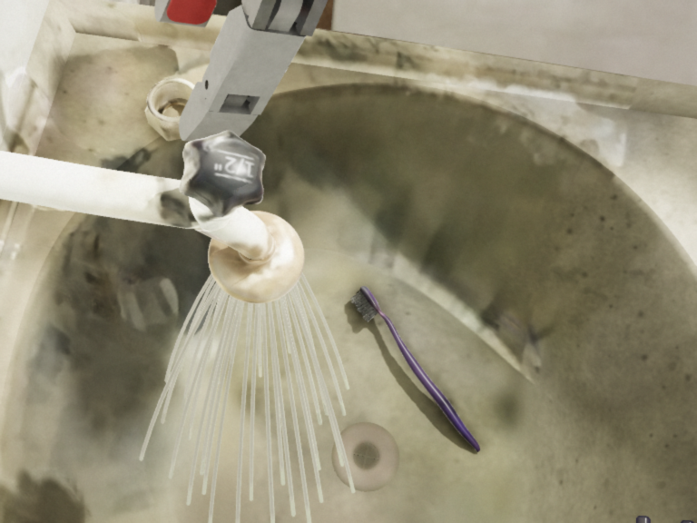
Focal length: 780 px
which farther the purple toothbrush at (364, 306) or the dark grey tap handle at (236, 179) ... The purple toothbrush
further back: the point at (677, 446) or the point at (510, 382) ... The point at (510, 382)
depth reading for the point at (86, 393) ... 58.9 cm
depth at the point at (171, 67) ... 60.4 cm
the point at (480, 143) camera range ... 64.2 cm
